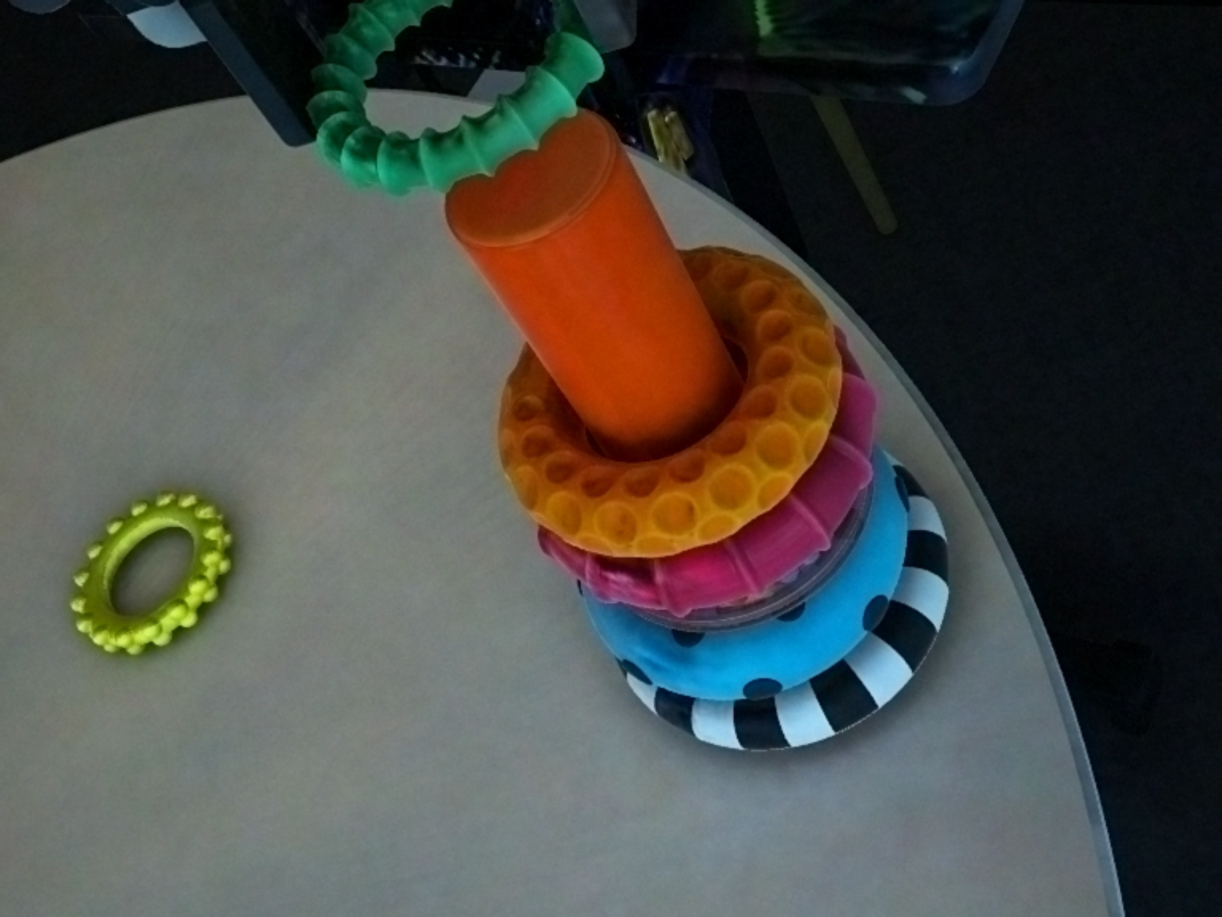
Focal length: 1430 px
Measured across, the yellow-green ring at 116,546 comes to 7 centimeters.
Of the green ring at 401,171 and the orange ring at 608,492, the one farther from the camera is the orange ring.
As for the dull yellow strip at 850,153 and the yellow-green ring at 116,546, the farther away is the dull yellow strip.
